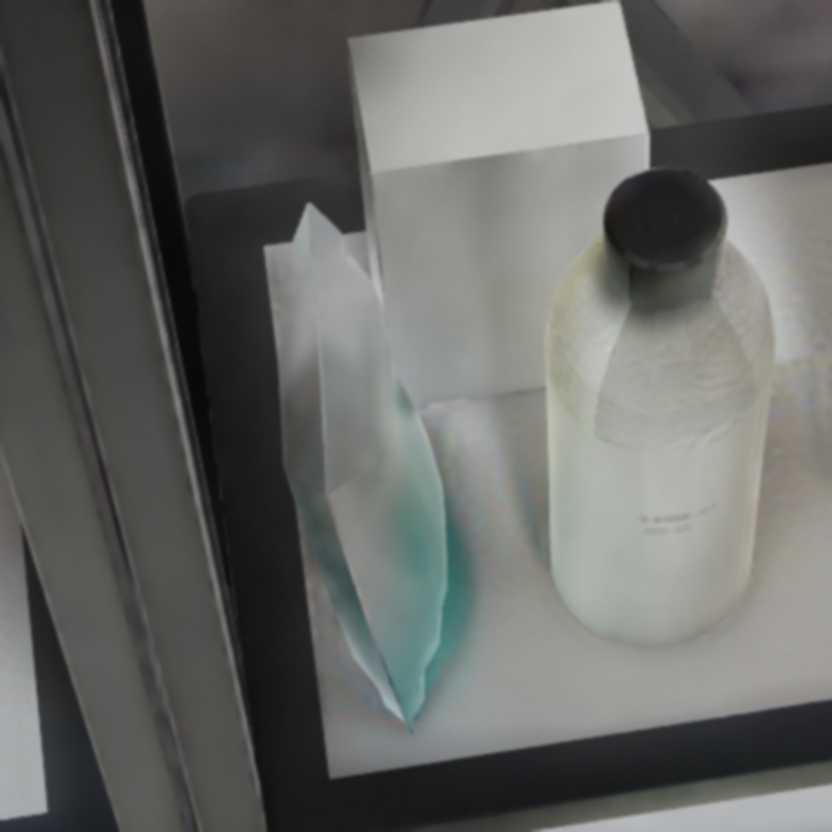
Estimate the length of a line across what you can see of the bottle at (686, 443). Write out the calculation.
Real span ~ 7.9 cm
Edges: (547, 438), (763, 447)
Span in pixels = sqrt((763 - 547)**2 + (447 - 438)**2) = 216 px
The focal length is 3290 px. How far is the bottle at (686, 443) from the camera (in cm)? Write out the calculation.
Depth = focal length * real span / span in pixels = 3290 * 7.9 / 216 = 120.3 cm
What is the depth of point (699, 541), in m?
1.229
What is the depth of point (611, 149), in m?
1.236
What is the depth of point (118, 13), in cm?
124.6
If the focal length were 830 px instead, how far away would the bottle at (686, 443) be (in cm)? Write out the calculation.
Depth = focal length * real span / span in pixels = 830 * 7.9 / 216 = 30.4 cm
